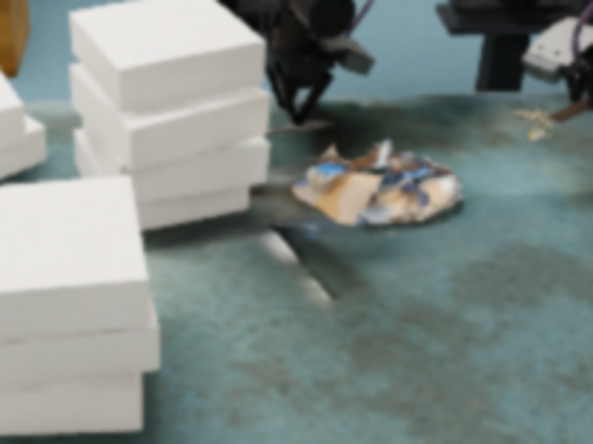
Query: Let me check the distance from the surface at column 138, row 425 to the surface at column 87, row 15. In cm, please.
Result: roughly 49.0 centimetres
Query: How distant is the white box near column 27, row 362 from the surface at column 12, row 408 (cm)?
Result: I get 5.0 centimetres.
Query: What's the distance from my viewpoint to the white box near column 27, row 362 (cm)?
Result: It's about 81.1 centimetres away.
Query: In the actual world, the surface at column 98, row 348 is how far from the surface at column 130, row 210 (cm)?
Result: Close to 12.9 centimetres.
